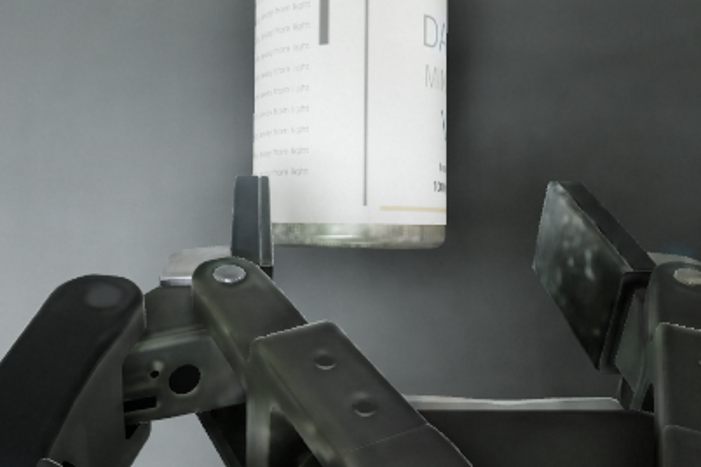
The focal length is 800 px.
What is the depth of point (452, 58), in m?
0.238
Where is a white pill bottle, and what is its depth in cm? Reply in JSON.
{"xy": [328, 65], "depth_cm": 18.8}
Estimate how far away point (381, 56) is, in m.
0.188
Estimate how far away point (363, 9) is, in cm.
18.8
